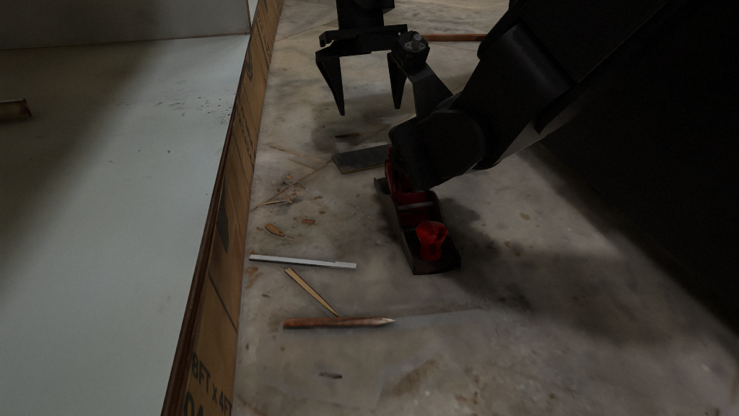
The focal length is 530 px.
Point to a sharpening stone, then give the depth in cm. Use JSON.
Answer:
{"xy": [364, 158], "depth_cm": 70.1}

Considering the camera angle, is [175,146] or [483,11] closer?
[175,146]

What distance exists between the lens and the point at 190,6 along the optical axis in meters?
0.813

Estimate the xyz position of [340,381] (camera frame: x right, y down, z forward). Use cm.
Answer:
(-2.2, 13.3, 40.7)

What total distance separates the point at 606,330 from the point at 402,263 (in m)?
0.191

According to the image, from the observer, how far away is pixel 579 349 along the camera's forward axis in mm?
428

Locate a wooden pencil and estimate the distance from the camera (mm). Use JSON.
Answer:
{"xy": [299, 323], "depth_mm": 451}

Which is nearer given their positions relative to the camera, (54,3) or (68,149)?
(68,149)

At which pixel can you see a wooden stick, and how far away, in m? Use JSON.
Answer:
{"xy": [439, 39], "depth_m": 1.159}

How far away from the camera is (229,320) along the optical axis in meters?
0.413

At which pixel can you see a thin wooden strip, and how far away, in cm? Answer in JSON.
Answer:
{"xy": [297, 279], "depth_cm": 50.4}

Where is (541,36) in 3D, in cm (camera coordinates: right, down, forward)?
(10.9, -10.9, 33.7)

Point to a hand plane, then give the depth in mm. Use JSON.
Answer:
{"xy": [419, 245], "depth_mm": 541}

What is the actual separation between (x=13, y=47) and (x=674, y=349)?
3.127ft

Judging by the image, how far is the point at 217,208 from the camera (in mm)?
422

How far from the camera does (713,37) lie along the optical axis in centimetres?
39.0

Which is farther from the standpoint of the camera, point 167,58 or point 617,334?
point 167,58

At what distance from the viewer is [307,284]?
1.633 ft

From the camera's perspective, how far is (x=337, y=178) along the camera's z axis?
26.35 inches

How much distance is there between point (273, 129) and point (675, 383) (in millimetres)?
603

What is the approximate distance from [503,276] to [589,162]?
16.3 centimetres

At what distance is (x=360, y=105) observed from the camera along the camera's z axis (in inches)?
34.21
